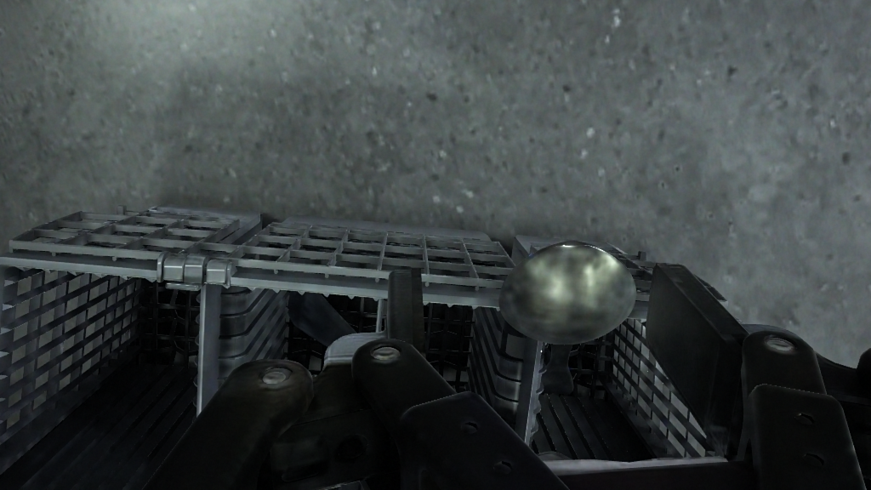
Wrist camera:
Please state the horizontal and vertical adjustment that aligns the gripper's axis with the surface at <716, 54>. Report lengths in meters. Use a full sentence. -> Lining the jaws up with the surface at <716, 54> requires a translation of 0.106 m to the right and 0.040 m up.
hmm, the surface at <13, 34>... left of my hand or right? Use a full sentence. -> Relative to my fingers, the surface at <13, 34> is on my left.
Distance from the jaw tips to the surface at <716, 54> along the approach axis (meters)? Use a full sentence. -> The approach-axis offset between the TCP and the surface at <716, 54> is 0.150 m.
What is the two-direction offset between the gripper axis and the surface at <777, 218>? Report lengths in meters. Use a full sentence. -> The sideways and vertical offset from the gripper's axis to the surface at <777, 218> is 0.139 m to the right and 0.031 m down.
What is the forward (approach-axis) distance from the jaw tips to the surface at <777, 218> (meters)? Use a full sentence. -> Moving straight along its axis, the tool tip reaches the level of the surface at <777, 218> after 0.137 m.
